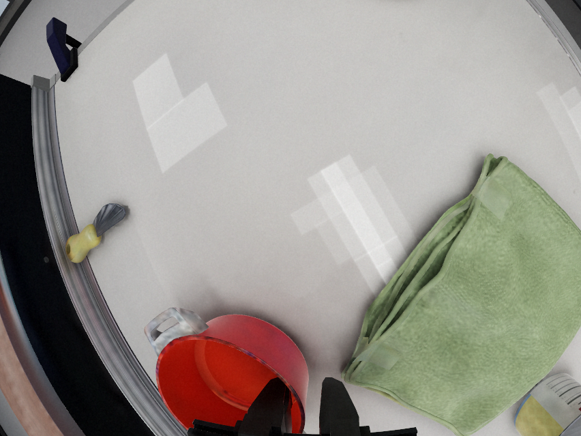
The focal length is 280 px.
Measured at the fingertips, my distance to point (354, 182) is 12.2 cm.
Point (377, 142) is located 14.7 cm from the end effector's fingertips.
The distance separating point (303, 43) from the fingertips is 21.0 cm.
